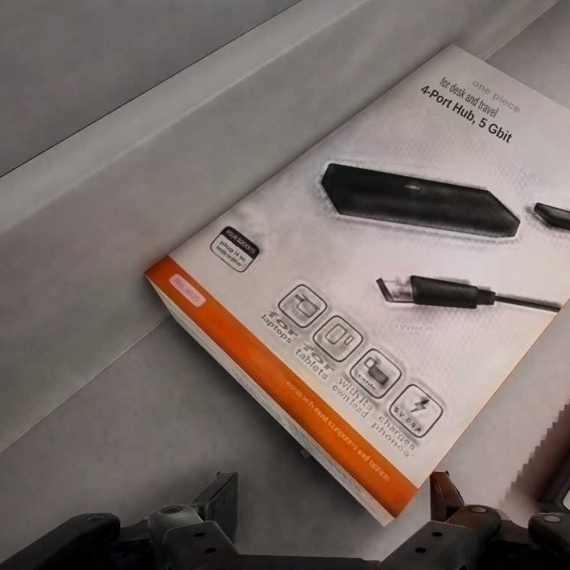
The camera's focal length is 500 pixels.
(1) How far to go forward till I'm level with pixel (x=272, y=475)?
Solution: around 0.015 metres
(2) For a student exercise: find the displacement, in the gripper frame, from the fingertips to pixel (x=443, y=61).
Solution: 0.053 metres to the right, 0.199 metres up, 0.051 metres forward
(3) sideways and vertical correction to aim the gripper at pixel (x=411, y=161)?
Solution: 0.033 metres to the right, 0.137 metres up
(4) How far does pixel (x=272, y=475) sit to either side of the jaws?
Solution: 0.026 metres to the left
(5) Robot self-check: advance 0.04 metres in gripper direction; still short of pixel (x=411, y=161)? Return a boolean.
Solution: false
